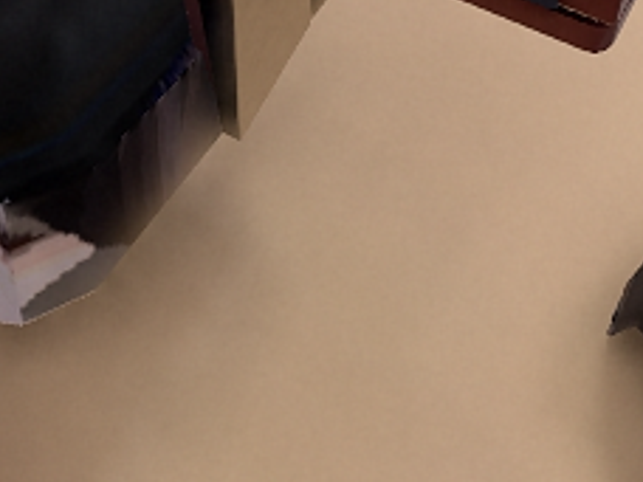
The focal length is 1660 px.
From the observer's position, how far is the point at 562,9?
170 mm

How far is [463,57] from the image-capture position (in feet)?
1.12

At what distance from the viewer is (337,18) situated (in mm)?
345

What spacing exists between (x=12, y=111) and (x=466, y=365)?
0.330 feet

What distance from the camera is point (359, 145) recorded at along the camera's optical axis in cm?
32.3

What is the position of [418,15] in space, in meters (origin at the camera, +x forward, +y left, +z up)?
(0.349, -0.020, 0.047)

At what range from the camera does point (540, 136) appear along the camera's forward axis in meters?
0.33

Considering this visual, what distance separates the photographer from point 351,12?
0.35m

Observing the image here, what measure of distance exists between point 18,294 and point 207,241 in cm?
7.3

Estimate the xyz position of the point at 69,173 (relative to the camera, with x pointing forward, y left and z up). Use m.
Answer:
(0.226, 0.035, 0.009)

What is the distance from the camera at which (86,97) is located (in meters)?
0.23

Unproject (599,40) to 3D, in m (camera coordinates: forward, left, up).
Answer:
(0.172, -0.028, 0.020)

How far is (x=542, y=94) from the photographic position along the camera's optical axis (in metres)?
0.34

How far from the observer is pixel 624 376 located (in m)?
0.30
